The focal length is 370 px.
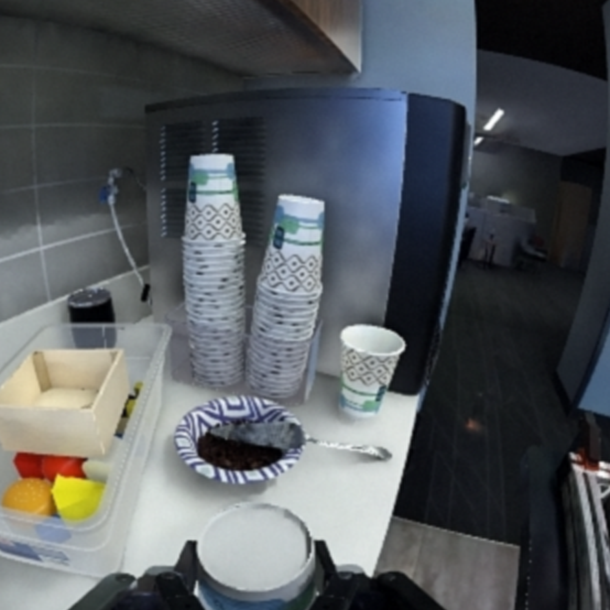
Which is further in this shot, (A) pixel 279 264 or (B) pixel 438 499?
(B) pixel 438 499

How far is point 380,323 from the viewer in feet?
1.802

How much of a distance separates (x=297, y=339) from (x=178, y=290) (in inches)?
11.48

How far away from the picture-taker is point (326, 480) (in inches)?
15.45

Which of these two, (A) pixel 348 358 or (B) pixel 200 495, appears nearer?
(B) pixel 200 495

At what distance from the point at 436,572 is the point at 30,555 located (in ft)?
4.283

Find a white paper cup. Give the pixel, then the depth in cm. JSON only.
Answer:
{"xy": [381, 356], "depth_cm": 44.7}

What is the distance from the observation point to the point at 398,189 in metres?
0.480

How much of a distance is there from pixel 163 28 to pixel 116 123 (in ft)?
0.687

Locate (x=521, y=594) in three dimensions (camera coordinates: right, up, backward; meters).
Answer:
(0.238, -0.288, -0.258)

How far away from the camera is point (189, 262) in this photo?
488 mm

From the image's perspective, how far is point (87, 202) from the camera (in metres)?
0.578

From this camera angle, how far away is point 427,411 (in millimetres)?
1960

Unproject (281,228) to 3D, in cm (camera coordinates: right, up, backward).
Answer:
(-2.8, 9.5, -45.1)

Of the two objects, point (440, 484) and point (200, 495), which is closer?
point (200, 495)

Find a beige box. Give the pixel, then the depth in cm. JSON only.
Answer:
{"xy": [39, 416], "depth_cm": 28.4}

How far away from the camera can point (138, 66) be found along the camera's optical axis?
1.963 feet

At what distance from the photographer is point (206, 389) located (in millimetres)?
542

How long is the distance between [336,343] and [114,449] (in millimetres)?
365
